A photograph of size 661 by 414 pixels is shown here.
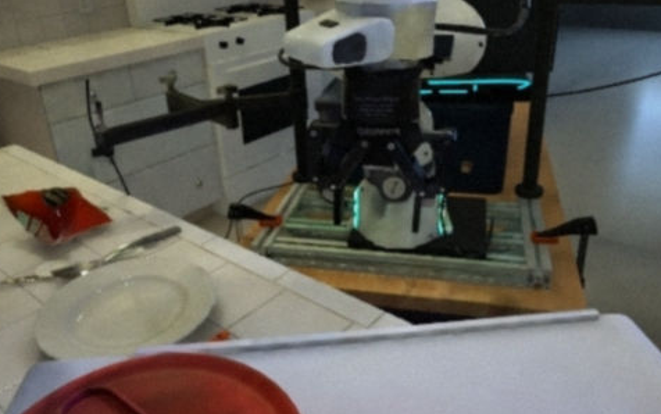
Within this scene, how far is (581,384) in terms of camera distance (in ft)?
1.02

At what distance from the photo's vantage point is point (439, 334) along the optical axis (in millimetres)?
350

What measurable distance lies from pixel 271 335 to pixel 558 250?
0.60 metres

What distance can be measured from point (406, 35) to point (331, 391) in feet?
0.95

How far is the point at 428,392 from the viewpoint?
0.31 metres

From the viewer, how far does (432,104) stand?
46.08 inches

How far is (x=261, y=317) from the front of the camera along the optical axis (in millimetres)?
702

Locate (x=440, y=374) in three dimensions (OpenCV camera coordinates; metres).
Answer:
(0.060, 0.091, 0.321)

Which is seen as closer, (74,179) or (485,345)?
(485,345)

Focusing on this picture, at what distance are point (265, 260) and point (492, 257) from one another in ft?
1.26

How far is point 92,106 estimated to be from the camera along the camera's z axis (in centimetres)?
223.6

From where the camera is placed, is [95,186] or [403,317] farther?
[95,186]

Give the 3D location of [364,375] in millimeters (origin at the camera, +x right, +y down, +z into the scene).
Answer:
(19, 93, 322)

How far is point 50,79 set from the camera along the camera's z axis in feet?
6.76

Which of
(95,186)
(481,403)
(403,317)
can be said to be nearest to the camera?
(481,403)

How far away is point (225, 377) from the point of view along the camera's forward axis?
243 mm

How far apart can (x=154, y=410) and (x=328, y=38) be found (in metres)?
0.31
